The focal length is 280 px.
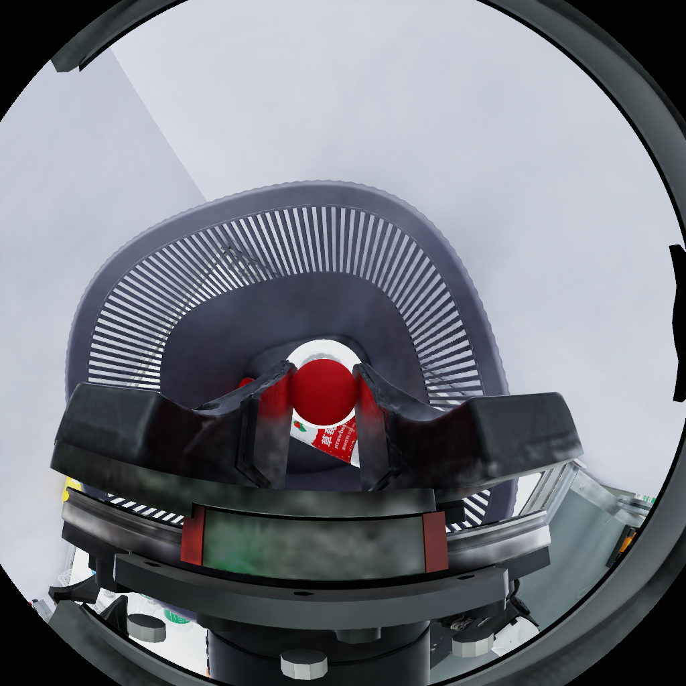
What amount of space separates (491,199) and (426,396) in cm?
15.3

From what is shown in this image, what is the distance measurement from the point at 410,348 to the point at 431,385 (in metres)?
0.04

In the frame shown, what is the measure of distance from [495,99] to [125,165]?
0.36 m

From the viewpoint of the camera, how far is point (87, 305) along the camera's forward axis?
129mm

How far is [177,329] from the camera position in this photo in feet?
0.76

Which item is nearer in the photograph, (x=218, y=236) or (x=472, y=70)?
(x=472, y=70)

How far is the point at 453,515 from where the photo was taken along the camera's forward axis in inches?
2.68

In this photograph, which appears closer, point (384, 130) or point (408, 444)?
point (408, 444)

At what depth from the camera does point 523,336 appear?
237 mm

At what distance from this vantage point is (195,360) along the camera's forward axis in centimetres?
27.7

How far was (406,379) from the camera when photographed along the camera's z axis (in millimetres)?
262

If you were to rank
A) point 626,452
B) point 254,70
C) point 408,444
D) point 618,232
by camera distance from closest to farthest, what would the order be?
point 408,444 < point 618,232 < point 254,70 < point 626,452

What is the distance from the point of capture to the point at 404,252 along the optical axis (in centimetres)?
16.4

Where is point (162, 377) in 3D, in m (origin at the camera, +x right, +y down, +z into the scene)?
(-0.166, 0.032, 0.220)

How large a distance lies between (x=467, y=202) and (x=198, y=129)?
0.27m

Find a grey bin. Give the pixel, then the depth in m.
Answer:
[286,317], 0.324 m

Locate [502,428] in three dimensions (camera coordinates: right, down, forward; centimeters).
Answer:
(2.3, 1.2, 3.5)

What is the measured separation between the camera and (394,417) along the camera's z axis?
0.08 metres
